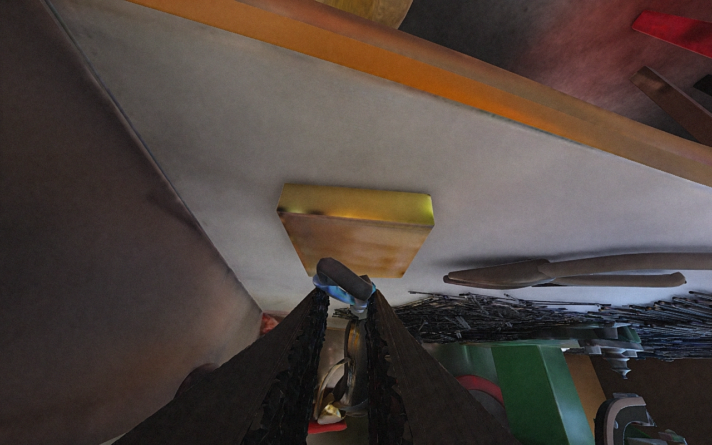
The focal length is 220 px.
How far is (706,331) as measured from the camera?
0.242m

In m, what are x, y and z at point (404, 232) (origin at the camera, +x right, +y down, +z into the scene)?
(0.022, 0.004, 0.101)

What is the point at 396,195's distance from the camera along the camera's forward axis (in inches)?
4.05

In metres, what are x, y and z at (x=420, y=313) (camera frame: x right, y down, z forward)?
(0.093, 0.131, 0.324)

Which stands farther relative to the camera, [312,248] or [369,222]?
[312,248]

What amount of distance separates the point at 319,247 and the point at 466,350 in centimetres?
61.6

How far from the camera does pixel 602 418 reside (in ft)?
0.826

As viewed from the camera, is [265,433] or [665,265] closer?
[265,433]

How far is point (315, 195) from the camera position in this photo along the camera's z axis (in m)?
0.101

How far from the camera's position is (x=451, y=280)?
0.166 m

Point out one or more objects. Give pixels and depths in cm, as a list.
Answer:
- square block (390, 227): 9.9 cm
- pliers (552, 273): 14.6 cm

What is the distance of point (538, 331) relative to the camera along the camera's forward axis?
33.9 cm

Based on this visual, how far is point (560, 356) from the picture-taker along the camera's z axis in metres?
0.396

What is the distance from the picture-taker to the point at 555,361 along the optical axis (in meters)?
0.389

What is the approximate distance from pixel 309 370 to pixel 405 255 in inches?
2.74

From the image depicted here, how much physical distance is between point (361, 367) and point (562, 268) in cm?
33.3

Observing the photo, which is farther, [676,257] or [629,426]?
[629,426]
